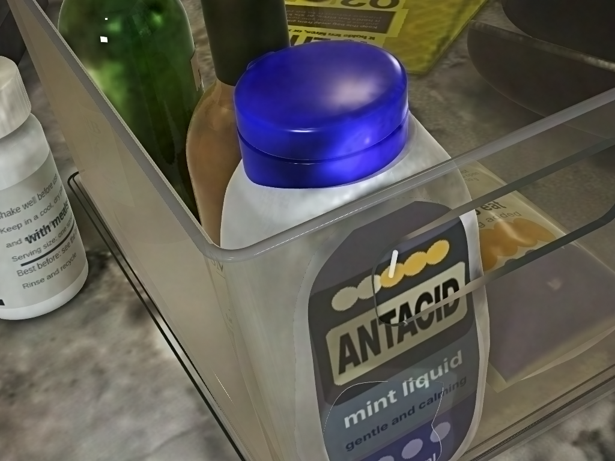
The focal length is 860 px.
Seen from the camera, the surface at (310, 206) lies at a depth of 189 mm.
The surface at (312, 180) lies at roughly 188 mm from the camera.
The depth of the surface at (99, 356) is 333 mm.
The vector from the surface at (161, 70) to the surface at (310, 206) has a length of 154 mm.
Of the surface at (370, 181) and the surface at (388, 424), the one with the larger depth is the surface at (388, 424).
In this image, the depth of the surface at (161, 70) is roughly 322 mm.
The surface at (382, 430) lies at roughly 233 mm from the camera.
